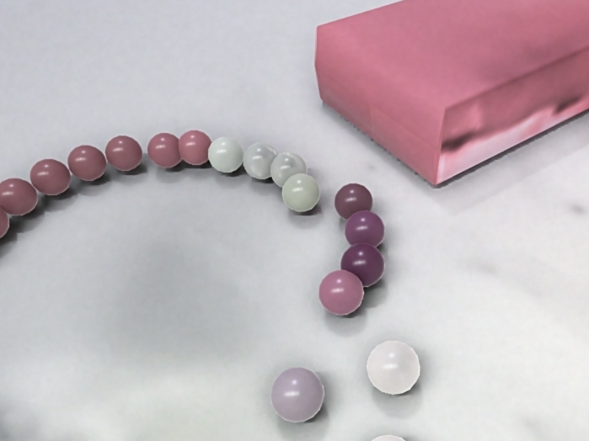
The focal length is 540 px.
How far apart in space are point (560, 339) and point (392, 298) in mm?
27

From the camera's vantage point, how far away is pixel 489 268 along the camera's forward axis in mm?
90

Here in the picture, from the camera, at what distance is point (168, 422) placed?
0.07 metres

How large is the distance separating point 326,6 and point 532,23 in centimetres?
7.2

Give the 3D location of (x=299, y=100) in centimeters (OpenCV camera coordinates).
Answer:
(0.2, -2.9, 13.1)

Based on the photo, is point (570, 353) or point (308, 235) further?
point (308, 235)

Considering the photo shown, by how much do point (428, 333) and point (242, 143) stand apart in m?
0.06

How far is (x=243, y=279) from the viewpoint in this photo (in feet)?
0.30

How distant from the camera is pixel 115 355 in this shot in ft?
0.28

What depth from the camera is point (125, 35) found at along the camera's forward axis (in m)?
0.16

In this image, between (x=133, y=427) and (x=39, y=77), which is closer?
(x=133, y=427)

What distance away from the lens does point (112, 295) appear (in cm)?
9.3

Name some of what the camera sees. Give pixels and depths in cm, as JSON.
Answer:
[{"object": "pink pack", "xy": [569, 55], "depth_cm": 10.2}, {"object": "pink bracelet", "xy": [128, 156], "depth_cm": 11.1}]

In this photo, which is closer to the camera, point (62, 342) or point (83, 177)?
point (62, 342)

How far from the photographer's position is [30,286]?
0.10 metres

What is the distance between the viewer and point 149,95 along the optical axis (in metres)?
0.14

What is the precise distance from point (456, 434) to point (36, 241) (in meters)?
0.08

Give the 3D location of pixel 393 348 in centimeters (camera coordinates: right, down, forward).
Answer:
(1.4, 1.8, 7.1)
